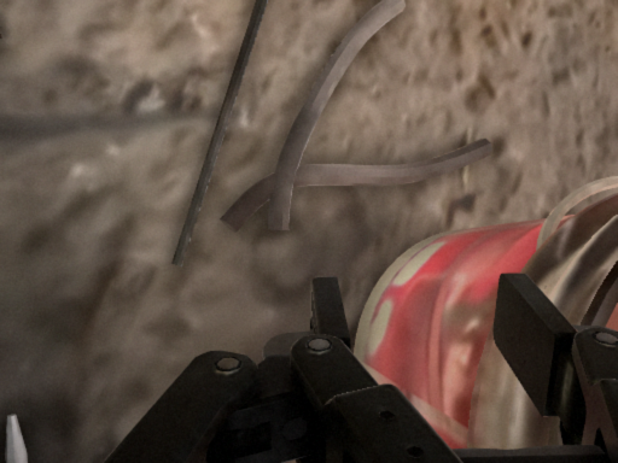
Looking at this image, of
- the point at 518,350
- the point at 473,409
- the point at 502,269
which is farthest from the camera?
the point at 502,269

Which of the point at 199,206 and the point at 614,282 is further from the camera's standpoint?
the point at 199,206

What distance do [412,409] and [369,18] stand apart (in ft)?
1.053

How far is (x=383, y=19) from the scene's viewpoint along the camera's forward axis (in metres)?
0.373

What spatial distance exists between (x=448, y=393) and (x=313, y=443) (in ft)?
0.467

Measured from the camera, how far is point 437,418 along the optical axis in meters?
0.253

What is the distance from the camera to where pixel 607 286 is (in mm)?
185

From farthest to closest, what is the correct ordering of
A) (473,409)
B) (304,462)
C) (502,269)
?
(502,269) > (473,409) > (304,462)

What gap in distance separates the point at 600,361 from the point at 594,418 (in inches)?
0.62

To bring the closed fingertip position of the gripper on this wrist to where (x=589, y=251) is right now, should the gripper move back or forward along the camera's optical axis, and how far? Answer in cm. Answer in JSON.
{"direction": "forward", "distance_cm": 3.5}

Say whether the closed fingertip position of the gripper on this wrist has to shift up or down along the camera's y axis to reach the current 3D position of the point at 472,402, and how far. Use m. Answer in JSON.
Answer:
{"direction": "down", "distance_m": 0.042}

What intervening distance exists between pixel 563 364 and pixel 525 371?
0.019 m

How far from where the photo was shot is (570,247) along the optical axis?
22.5 centimetres

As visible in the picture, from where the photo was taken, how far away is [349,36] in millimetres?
365

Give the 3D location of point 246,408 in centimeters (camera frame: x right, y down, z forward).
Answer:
(-1.2, 3.3, 11.0)

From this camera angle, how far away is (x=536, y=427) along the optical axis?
18.8 centimetres

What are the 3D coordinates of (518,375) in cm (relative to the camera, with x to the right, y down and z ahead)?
(5.3, 3.7, 15.1)

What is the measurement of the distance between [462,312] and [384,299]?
0.291ft

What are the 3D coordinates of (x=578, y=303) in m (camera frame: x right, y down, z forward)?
(0.089, 0.024, 0.195)

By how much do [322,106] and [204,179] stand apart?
0.274 ft

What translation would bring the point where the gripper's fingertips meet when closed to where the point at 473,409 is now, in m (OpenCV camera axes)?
(0.029, 0.044, 0.044)

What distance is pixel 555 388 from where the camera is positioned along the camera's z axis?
13.2cm

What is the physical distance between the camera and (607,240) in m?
0.204

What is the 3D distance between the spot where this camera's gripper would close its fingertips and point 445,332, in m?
0.103

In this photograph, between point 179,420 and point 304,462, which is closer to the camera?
point 179,420

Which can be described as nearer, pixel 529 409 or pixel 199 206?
pixel 529 409

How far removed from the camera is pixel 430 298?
0.294 m
